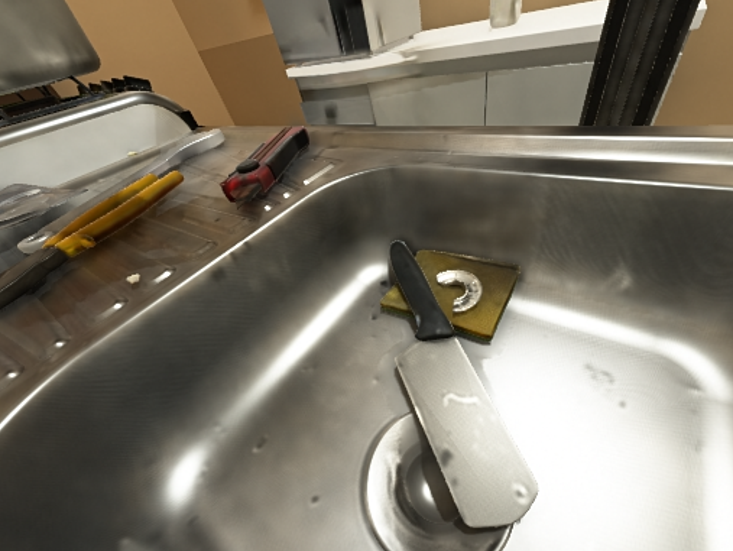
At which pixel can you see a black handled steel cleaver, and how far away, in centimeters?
(506, 489), 14.9 centimeters

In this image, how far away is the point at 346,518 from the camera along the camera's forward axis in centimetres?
16.6

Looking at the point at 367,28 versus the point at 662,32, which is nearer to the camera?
the point at 662,32

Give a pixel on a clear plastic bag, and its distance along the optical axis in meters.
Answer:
[5,206], 0.348 meters

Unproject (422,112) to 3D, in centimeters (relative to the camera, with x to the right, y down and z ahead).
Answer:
(19.6, -50.6, 96.6)

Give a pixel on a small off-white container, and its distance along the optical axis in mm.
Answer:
(499,10), 844 mm

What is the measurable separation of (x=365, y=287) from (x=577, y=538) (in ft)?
0.827

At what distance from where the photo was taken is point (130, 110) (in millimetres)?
531

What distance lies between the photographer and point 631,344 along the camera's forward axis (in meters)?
0.193

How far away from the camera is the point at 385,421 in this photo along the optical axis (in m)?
0.205

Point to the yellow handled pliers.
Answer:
(35, 271)

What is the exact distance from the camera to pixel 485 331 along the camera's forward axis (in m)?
0.225

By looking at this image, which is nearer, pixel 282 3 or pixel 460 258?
pixel 460 258

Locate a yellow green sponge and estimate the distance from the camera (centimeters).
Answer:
(493, 310), 23.6 centimeters

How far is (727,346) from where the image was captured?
16.4 centimetres

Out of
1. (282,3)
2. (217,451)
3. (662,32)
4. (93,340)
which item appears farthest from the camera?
(282,3)

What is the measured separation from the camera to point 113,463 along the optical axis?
18.9cm

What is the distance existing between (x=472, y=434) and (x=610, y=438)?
0.085 meters

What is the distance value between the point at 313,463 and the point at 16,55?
63.3cm

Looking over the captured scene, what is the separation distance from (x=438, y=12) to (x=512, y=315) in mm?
1442

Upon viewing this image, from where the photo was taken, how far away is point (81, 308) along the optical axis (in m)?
0.217

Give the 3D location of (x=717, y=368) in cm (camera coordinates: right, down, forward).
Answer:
(23.7, 6.3, 16.2)
